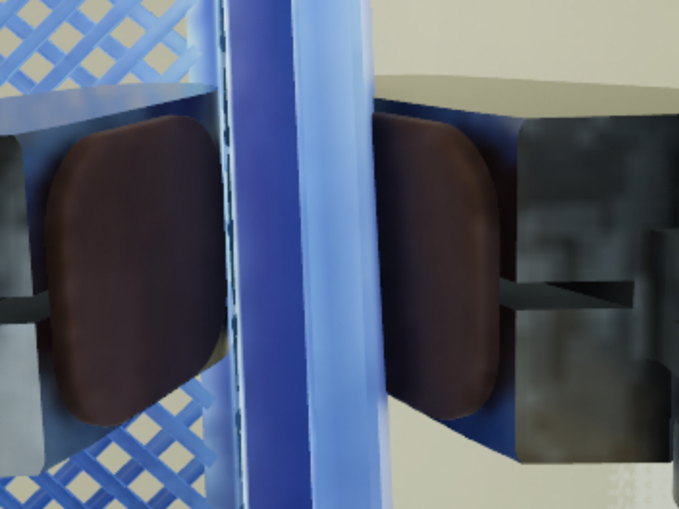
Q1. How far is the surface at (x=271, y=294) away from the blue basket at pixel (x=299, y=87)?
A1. 2.7cm

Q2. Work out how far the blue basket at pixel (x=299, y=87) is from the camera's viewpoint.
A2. 11.3cm

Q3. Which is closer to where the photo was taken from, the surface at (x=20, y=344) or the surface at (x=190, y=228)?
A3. The surface at (x=20, y=344)

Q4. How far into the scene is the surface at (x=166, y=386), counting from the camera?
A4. 12.3cm

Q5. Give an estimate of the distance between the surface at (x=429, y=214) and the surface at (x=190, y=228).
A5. 2.8cm

